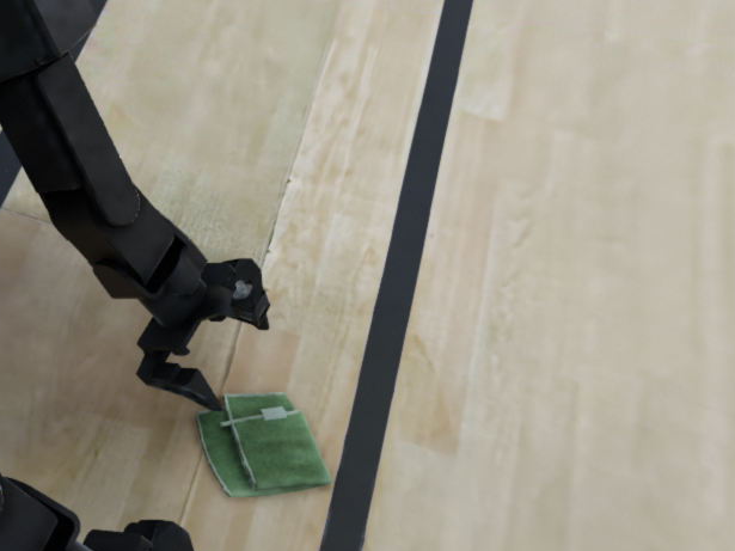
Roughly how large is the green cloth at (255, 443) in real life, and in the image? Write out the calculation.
True size ≈ 11.2 cm
Endpoints: (204, 455), (310, 431)
Apparent size = √((310 − 204)² + (455 − 431)²) = 109 px
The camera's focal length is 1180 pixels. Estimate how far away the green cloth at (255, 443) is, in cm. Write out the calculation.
Depth = focal length × true size / apparent size = 1180 × 11.2 / 109 = 121.2 cm
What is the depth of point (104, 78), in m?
1.429
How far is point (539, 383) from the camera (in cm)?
127.2
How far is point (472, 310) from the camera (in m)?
1.315
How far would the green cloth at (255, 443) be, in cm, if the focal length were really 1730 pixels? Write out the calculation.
Depth = focal length × true size / apparent size = 1730 × 11.2 / 109 = 177.8 cm
